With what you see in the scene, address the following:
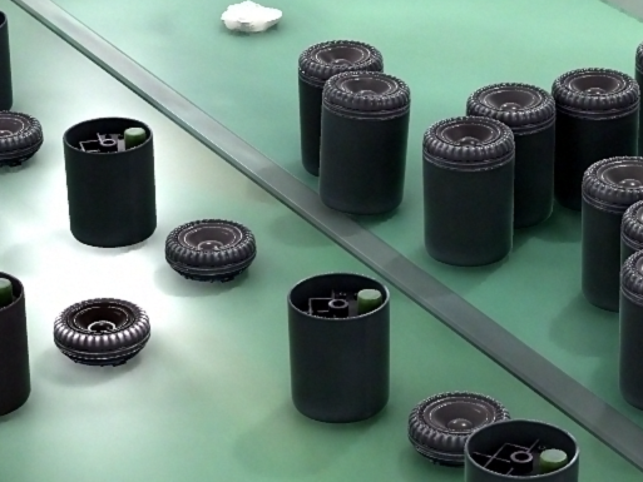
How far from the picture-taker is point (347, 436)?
62.70 inches

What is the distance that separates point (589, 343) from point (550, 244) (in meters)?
0.142

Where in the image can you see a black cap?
(214, 261)

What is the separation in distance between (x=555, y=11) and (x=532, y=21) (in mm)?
30

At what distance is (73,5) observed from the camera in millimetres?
2240

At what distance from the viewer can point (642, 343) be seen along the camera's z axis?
1587 mm

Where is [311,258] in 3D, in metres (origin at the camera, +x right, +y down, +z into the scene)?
(-0.007, 0.012, 1.805)

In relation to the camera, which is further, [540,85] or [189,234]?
[540,85]

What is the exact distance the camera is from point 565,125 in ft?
6.017

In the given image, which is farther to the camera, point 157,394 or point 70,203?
point 70,203

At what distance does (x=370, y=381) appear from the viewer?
5.230 ft

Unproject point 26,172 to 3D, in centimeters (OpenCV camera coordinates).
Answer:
(-21.6, -5.0, 194.1)

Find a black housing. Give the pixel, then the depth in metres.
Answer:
(321, 337), 1.575 metres

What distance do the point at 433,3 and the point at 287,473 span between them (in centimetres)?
76.0

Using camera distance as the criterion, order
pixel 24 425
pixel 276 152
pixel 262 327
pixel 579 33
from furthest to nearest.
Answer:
1. pixel 579 33
2. pixel 276 152
3. pixel 262 327
4. pixel 24 425

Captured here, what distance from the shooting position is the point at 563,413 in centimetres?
161.1

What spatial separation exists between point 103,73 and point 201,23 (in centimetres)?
12.7

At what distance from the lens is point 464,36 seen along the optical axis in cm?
215.8

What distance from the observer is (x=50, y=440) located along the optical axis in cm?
159.6
